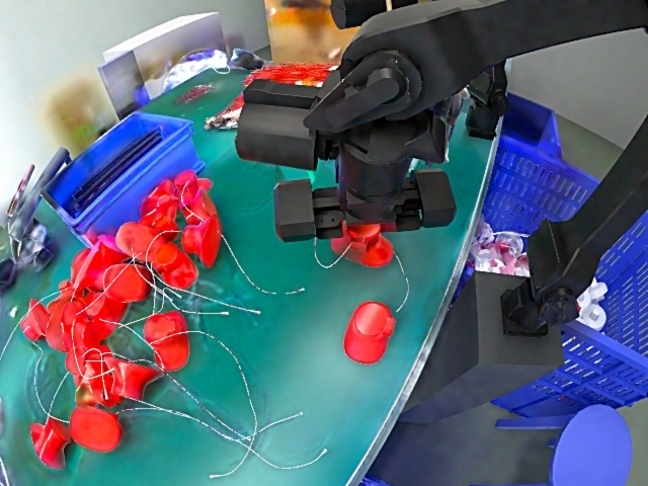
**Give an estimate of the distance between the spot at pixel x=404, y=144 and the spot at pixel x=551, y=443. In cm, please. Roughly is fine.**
The distance of the spot at pixel x=404, y=144 from the spot at pixel x=551, y=443 is about 125 cm.

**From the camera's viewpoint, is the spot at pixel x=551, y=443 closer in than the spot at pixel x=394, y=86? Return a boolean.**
false

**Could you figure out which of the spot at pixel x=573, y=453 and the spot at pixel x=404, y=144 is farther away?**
Seen from the camera, of the spot at pixel x=573, y=453 and the spot at pixel x=404, y=144 the further one is the spot at pixel x=573, y=453.

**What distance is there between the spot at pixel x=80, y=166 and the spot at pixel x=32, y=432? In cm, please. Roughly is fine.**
Measured in 3D, the distance from the spot at pixel x=80, y=166 to the spot at pixel x=32, y=432 is 50 cm.

